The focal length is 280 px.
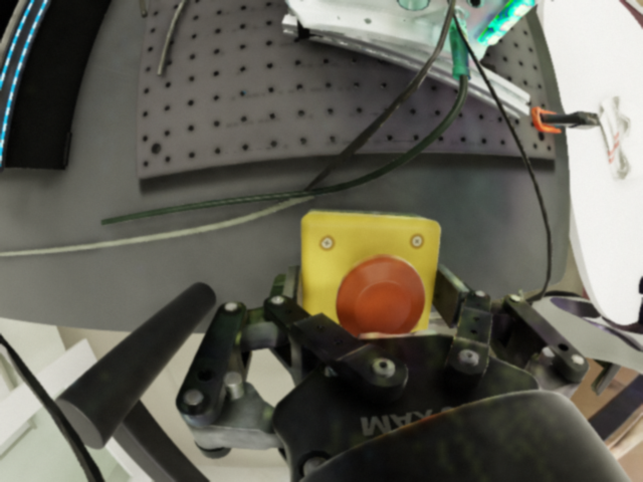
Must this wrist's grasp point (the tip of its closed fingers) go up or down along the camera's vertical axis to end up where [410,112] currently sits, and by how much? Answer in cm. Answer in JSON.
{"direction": "up", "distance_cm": 13.6}

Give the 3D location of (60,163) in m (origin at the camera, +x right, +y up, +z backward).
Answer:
(-0.301, 0.090, -0.218)

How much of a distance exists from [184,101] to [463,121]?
0.266 meters

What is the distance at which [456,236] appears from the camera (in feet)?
0.849

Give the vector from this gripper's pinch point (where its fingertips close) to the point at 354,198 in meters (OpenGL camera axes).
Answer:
(0.003, 0.058, -0.080)

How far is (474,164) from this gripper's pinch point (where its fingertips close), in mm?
179

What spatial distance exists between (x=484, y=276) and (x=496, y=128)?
158mm

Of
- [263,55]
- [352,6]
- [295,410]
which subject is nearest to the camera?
[295,410]

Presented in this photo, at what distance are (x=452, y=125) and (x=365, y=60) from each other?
0.102m

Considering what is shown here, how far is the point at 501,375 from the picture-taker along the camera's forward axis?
0.070 meters

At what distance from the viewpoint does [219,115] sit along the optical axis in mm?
224

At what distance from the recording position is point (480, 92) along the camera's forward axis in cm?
21.4

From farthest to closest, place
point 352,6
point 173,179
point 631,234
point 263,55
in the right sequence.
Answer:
point 631,234
point 173,179
point 263,55
point 352,6

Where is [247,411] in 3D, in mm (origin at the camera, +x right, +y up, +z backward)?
(-20, -47, -66)

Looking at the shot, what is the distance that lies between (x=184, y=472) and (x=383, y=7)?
342 millimetres

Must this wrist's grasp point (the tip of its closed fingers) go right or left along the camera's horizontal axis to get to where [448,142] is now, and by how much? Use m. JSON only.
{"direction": "right", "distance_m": 0.093}

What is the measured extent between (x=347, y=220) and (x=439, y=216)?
0.156 m

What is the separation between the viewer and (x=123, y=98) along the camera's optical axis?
223 mm

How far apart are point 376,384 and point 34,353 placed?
6.054 feet

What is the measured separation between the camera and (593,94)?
0.291 meters

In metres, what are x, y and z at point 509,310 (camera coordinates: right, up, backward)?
(0.085, -0.032, -0.105)

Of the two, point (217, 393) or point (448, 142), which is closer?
point (217, 393)

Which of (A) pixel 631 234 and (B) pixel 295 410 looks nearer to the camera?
(B) pixel 295 410

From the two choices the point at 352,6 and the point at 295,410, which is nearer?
the point at 295,410

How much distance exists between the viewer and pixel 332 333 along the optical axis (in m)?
0.085

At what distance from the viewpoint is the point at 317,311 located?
0.471ft

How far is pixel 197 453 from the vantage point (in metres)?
1.236
